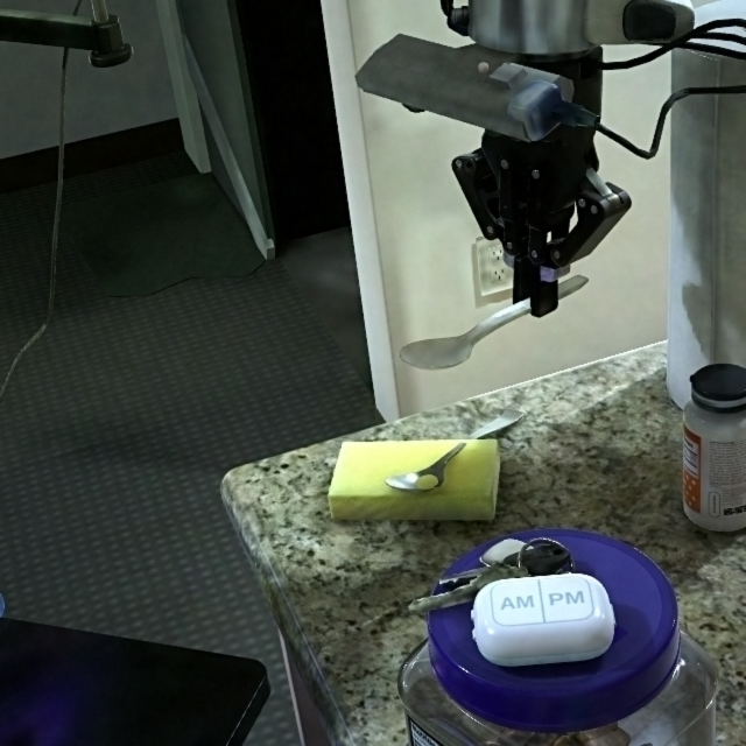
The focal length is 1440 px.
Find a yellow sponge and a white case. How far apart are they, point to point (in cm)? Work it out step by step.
Yellow sponge: pixel (473, 498), depth ≈ 98.5 cm
White case: pixel (507, 632), depth ≈ 61.4 cm
Gap in the image plane ≈ 2.7 cm
Depth gap = 98.5 − 61.4 = 37.1 cm
Distance = √(gap in the image plane² + depth gap²) = √(2.7² + 37.1²) = 37.2 cm
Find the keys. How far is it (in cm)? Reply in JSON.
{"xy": [539, 558], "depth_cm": 66.7}
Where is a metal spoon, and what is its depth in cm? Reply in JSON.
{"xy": [403, 484], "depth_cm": 99.5}
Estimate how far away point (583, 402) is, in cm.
110.3
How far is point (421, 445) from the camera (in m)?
1.04
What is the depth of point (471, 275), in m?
2.49
